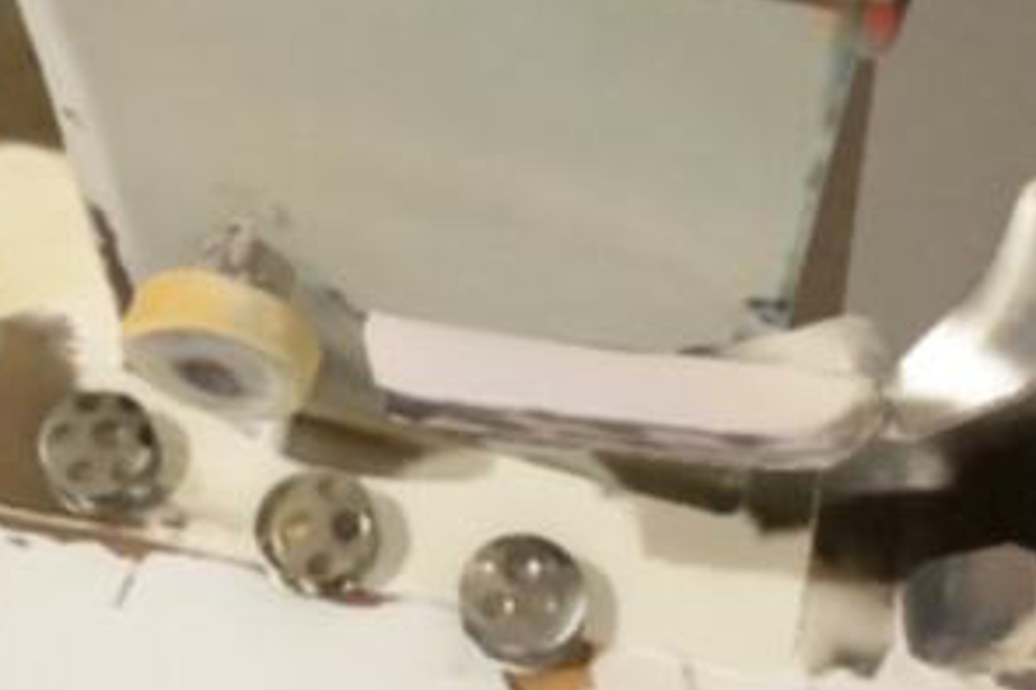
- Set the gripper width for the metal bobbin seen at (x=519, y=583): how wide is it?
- Best guess: 0.024 m.
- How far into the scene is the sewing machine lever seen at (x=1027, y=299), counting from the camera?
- Roughly 0.245 m from the viewpoint.
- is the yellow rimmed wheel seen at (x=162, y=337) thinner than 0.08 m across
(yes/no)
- yes
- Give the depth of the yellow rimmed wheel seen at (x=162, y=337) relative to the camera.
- 0.278 m, roughly.
